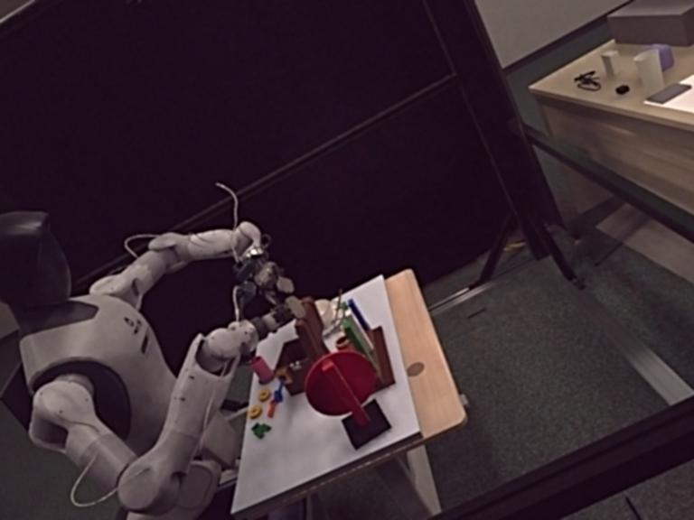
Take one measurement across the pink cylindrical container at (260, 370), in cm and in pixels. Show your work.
True span ~ 9.4 cm
Edge pixels: (255, 356), (270, 383)
Apparent span = sqrt((270 - 255)**2 + (383 - 356)**2) = 31 px
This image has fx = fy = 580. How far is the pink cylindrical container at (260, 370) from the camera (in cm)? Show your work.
Distance = focal length * true span / apparent span = 580 * 9.4 / 31 = 175.9 cm
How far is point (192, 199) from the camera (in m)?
2.957
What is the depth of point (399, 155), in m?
2.831
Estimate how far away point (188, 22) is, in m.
2.586
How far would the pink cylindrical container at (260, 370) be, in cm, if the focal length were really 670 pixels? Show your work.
Distance = focal length * true span / apparent span = 670 * 9.4 / 31 = 203.2 cm
